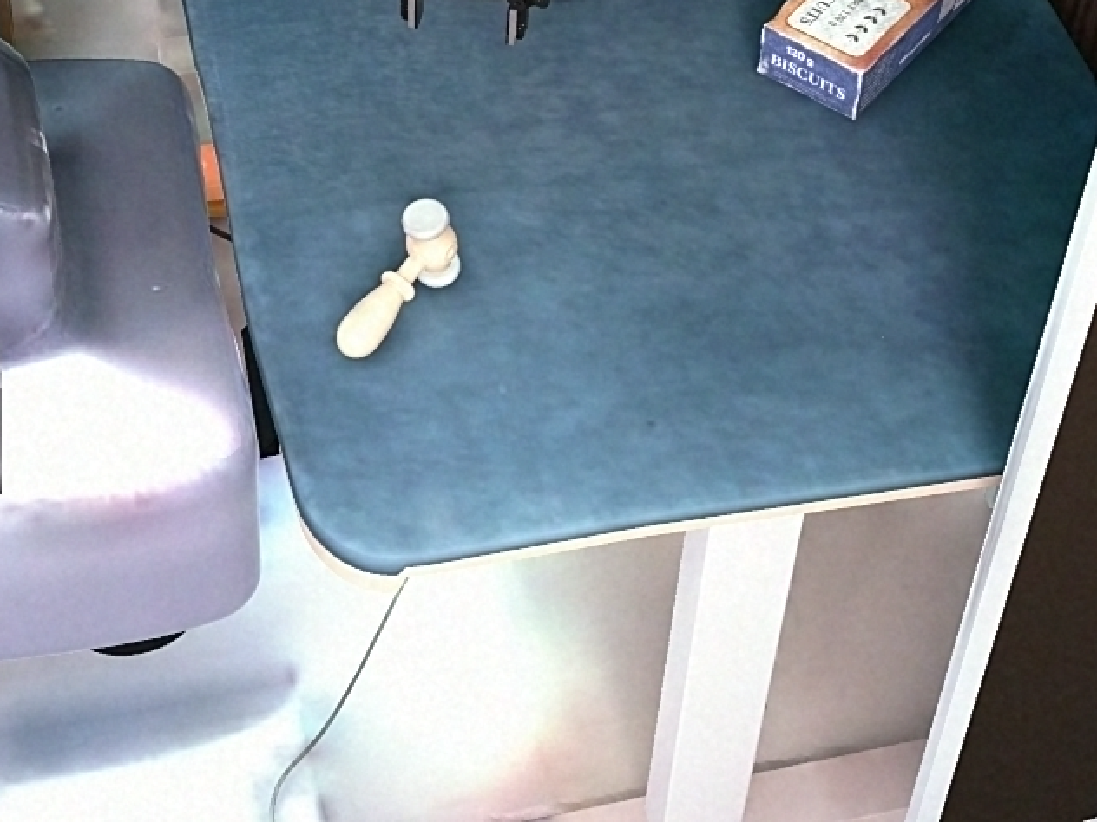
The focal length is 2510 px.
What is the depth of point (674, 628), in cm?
211.9
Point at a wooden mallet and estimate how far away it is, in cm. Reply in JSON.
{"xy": [374, 309], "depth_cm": 180.4}
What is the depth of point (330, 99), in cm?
200.7
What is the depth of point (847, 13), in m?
2.037
